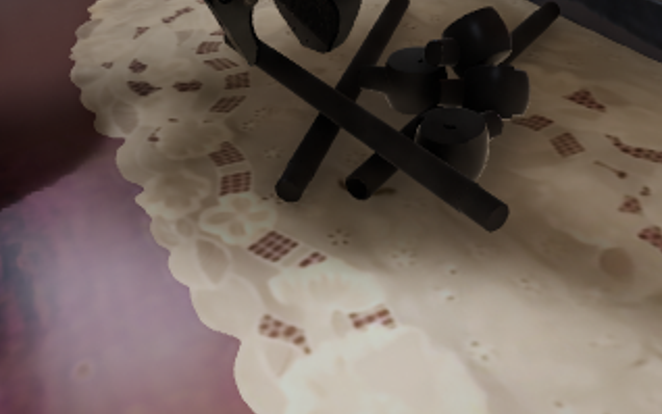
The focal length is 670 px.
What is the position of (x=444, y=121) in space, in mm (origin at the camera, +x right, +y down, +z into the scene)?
(52, -39, 305)

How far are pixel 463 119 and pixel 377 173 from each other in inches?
1.83

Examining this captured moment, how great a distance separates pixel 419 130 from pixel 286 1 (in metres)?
0.12

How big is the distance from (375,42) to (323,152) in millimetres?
114

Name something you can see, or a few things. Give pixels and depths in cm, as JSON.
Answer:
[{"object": "black rod", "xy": [365, 188], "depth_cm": 31.1}]

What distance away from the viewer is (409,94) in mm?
352

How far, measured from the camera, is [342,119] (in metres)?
0.32

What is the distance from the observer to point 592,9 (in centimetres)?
42.1

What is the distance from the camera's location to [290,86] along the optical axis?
35.6 cm

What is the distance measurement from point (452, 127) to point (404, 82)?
0.06 m

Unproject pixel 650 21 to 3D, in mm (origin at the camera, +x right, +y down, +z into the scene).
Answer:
(184, -106, 384)

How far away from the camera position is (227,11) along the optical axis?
1.070 ft

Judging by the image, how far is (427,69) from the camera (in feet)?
1.15

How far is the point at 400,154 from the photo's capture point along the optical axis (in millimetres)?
291

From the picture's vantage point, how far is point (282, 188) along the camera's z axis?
304mm
